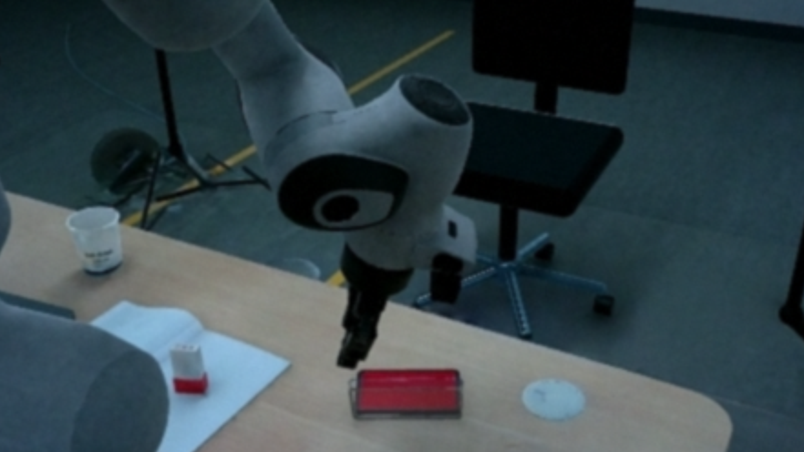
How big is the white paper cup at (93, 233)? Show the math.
Physical size ~ 10.6 cm
Edges: (91, 207), (97, 276)
Apparent size = sqrt((97 - 91)**2 + (276 - 207)**2) = 69 px
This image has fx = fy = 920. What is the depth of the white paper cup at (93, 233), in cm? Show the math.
Depth = focal length * physical size / apparent size = 920 * 10.6 / 69 = 141.3 cm
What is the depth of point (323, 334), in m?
1.248
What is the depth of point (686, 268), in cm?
272.1
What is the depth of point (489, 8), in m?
2.415
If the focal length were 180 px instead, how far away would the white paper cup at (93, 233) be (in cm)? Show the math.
Depth = focal length * physical size / apparent size = 180 * 10.6 / 69 = 27.7 cm
